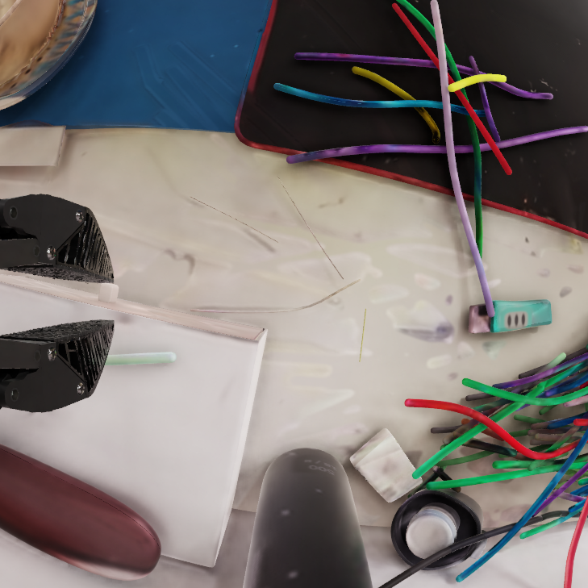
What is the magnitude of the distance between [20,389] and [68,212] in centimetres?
6.5

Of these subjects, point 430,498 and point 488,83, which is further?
point 488,83

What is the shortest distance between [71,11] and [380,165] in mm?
317

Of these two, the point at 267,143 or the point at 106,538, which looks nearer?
the point at 106,538

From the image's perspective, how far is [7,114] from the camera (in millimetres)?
292

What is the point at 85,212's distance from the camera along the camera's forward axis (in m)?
0.142

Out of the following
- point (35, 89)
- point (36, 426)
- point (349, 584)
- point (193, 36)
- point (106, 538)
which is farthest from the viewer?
point (193, 36)

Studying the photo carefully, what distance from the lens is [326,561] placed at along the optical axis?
0.533 ft

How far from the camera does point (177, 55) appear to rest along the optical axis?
0.994ft

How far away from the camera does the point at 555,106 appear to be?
1.008 feet

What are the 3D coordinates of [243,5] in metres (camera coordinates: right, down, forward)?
(-0.042, -0.263, 0.303)

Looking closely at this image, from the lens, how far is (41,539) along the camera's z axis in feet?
0.591

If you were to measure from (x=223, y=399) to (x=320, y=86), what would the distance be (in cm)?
25.2

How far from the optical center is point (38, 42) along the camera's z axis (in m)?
0.263

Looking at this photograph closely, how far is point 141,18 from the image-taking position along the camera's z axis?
298mm

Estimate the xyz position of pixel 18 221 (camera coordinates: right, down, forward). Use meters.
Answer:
(-0.081, -0.021, 0.099)

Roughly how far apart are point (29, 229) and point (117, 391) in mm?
141
